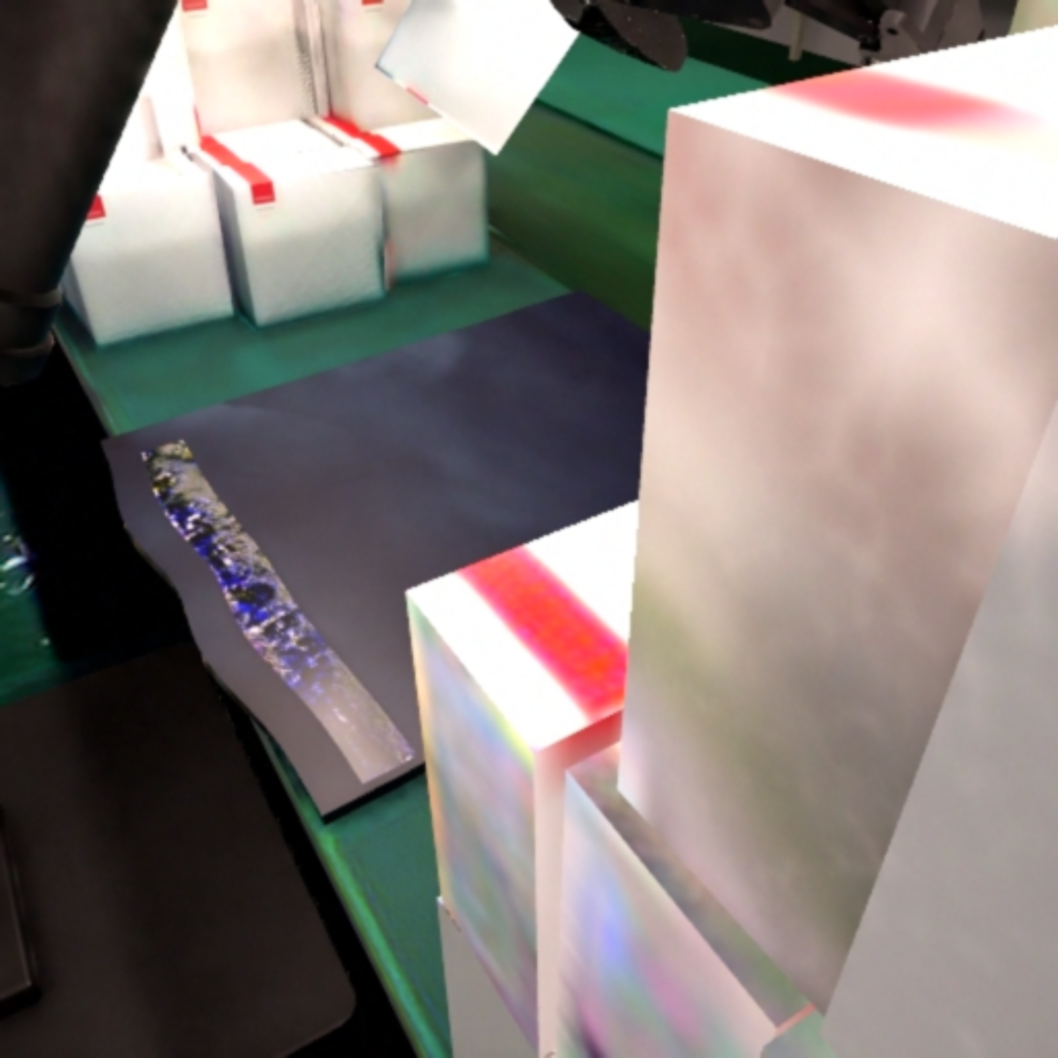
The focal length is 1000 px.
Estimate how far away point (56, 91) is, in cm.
23.4
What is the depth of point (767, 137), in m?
0.109
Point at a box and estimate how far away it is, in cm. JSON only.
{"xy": [143, 234], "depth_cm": 86.9}
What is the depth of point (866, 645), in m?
0.122
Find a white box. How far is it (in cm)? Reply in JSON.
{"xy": [315, 257], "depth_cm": 91.6}
